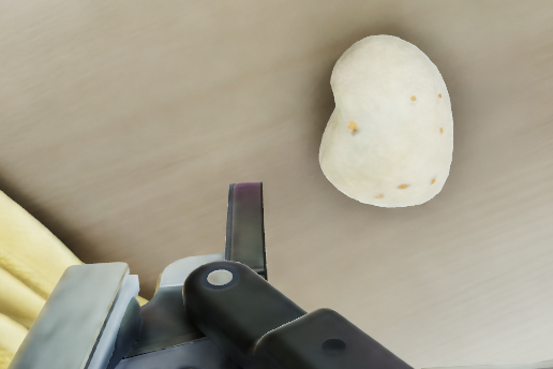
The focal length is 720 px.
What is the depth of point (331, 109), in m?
0.240
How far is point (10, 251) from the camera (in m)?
0.245
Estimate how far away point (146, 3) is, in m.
0.225
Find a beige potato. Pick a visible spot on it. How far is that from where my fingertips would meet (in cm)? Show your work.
Where the fingertips would meet: pixel (411, 195), depth ≈ 17.1 cm
Beige potato: pixel (370, 136), depth ≈ 20.9 cm
Forward = object depth − fingertip depth = 20.9 − 17.1 = 3.8 cm
Right of the fingertips ≈ -0.6 cm
Down from the fingertips ≈ -1.4 cm
Total distance = √(forward² + right² + down²) = √(3.8² + (-0.6)² + (-1.4)²) = 4.1 cm
